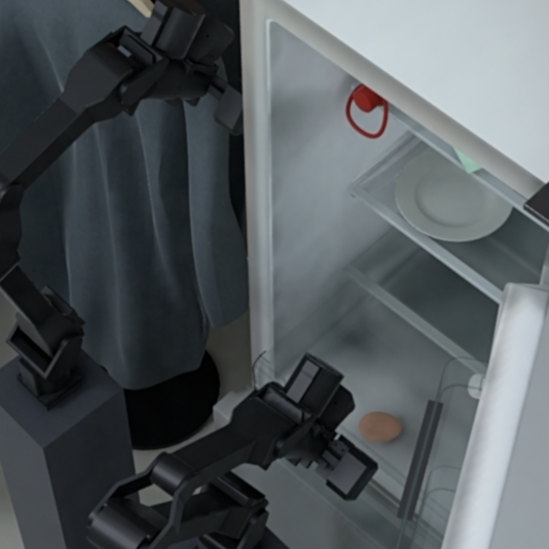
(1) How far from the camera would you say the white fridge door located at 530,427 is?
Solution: about 5.1 ft
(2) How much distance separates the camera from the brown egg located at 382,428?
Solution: about 8.0 ft
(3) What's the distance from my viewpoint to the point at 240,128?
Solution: about 7.1 ft
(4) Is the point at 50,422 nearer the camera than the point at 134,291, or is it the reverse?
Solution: the point at 50,422
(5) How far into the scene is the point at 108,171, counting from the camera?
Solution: about 8.5 ft
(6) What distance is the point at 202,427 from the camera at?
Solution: about 10.8 ft
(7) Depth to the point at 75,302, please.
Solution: about 9.5 ft
